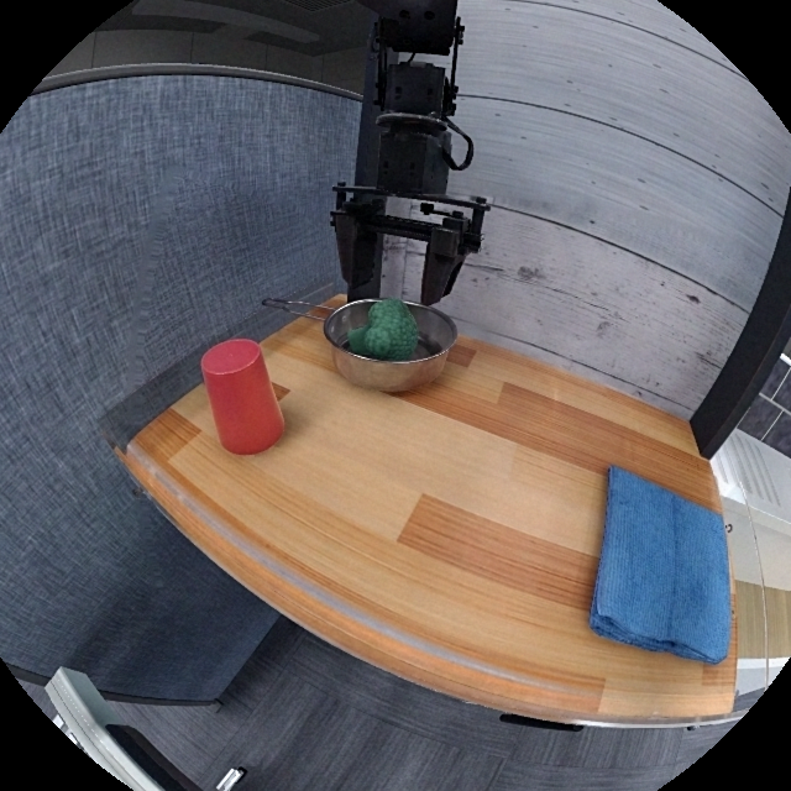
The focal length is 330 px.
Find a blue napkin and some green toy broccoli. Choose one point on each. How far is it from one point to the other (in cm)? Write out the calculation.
Blue napkin: at (656, 548), depth ~ 12.2 cm
Green toy broccoli: at (377, 340), depth ~ 20.5 cm
Difference in the image plane ~ 19.2 cm
Depth difference = 20.5 - 12.2 = 8.3 cm
Distance = sqrt(difference in the image plane**2 + depth difference**2) = sqrt(19.2**2 + 8.3**2) = 20.9 cm
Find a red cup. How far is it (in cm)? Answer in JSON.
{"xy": [255, 406], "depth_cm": 15.5}
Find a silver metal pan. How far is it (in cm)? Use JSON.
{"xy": [392, 375], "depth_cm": 20.5}
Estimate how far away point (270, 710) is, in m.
0.392
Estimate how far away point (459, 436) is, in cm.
19.2
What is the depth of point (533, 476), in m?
0.171
